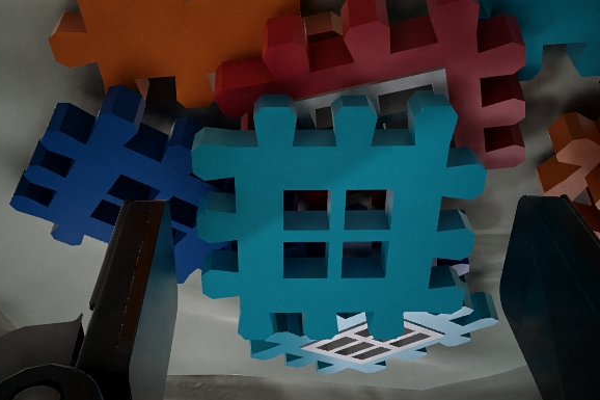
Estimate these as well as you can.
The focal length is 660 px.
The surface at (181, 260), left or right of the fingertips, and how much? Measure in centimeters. left by 3.1
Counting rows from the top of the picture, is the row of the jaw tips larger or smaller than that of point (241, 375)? smaller
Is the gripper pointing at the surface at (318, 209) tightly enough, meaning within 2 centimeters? yep
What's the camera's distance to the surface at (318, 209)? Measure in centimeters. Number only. 13.4
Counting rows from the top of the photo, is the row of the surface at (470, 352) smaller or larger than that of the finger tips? larger
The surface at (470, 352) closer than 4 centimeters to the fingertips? nope
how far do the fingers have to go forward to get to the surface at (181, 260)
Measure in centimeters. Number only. 2.5
